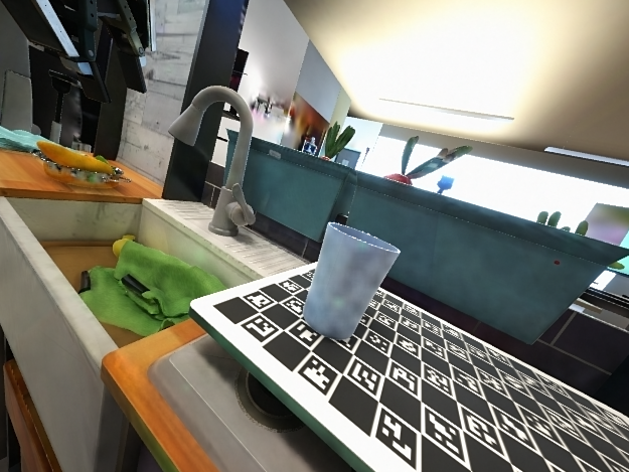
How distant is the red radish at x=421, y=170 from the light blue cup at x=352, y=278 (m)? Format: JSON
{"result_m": 0.221}
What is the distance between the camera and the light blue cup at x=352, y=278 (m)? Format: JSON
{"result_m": 0.123}
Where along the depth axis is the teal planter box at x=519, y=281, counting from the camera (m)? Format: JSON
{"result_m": 0.220}
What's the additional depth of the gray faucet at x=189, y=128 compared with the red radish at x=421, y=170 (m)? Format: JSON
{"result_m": 0.049}
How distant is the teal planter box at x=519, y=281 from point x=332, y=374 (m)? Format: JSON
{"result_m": 0.231}
